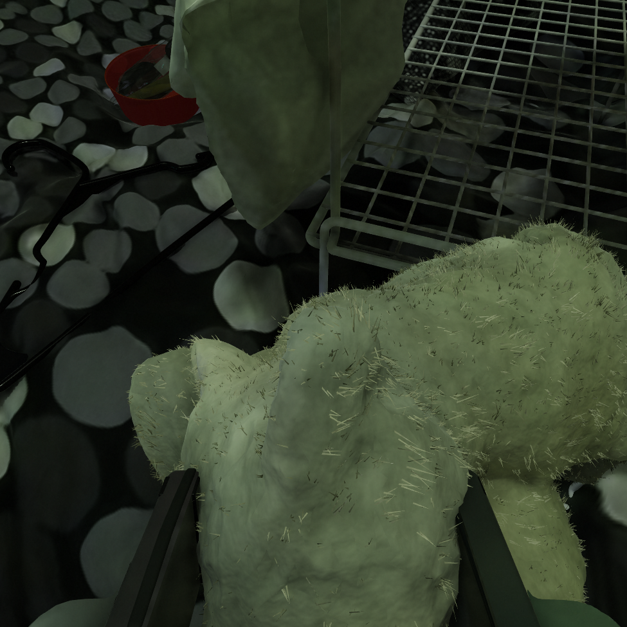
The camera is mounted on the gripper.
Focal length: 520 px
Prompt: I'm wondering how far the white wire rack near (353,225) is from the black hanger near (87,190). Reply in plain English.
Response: Best guess: 35.1 cm.

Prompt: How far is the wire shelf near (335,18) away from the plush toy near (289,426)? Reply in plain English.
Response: Roughly 21.2 cm.

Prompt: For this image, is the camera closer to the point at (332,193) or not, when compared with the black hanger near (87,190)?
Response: Yes.

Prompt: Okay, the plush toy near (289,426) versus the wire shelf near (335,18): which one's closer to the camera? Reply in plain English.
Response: The plush toy, I think.

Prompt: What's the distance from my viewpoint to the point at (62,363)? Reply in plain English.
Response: Around 41.9 cm.

